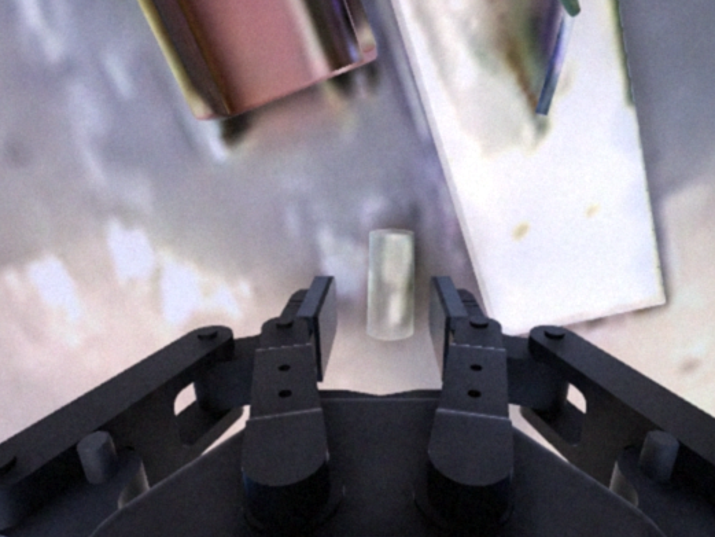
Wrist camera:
**Point 190,11: left or right of the hand?**
left

**How far is point 216,65 from me, looking through this camera in millimeters?**
roughly 138mm

**Need to align with point 216,65: what's my horizontal and vertical correction in millimeters?**
left by 53mm; up by 79mm

**Does point 221,73 sit on the left-hand side of the gripper in this picture? Return a boolean.**
true

**How far ahead, along the approach direction, is point 190,11 from the gripper fingers in millimeters?**
roughly 12mm

**What is the distance between the camera and point 221,73 in millimeters?**
roughly 139mm

